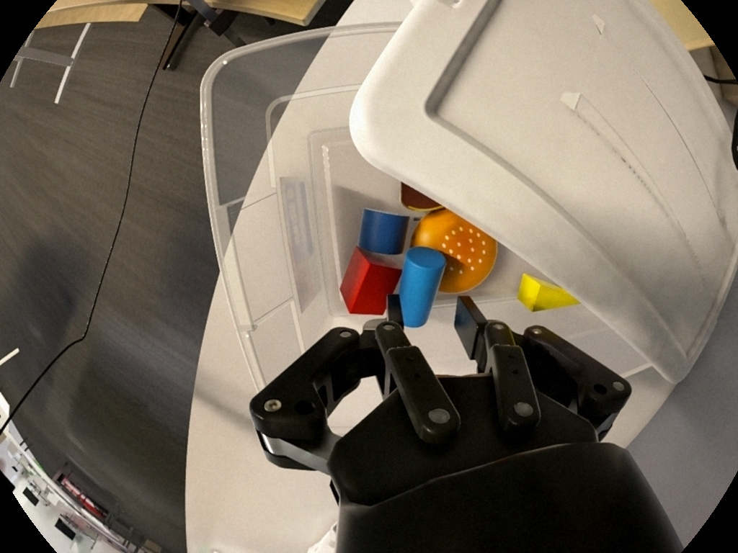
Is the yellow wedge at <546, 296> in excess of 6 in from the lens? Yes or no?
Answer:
yes
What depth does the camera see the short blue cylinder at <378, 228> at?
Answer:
8.0 in
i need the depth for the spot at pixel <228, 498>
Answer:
14.6 in
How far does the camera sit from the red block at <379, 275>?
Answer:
7.8 in
